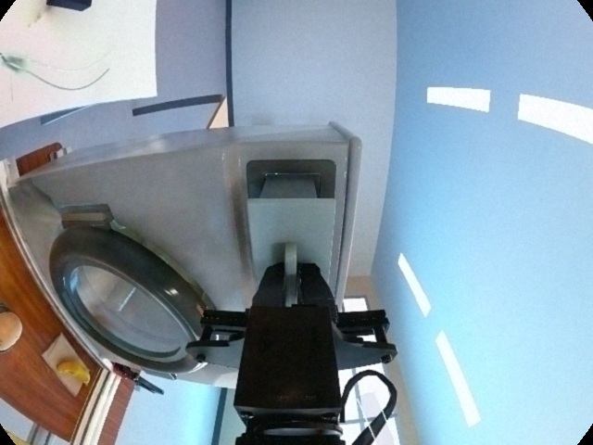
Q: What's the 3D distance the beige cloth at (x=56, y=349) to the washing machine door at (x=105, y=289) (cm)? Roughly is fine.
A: Between the beige cloth at (x=56, y=349) and the washing machine door at (x=105, y=289), the distance is 25 cm.
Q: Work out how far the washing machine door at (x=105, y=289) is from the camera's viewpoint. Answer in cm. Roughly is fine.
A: The washing machine door at (x=105, y=289) is at a depth of 22 cm.
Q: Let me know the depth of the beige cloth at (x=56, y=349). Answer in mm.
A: The estimated depth of the beige cloth at (x=56, y=349) from the camera is 250 mm.
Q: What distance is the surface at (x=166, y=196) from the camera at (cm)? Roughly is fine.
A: In camera coordinates, the surface at (x=166, y=196) has a depth of 18 cm.
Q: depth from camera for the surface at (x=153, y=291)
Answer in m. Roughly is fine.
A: The distance between the lens and the surface at (x=153, y=291) is 0.19 m.
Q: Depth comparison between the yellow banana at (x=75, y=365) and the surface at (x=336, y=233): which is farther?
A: Of the two, the yellow banana at (x=75, y=365) and the surface at (x=336, y=233), the farther is the yellow banana at (x=75, y=365).
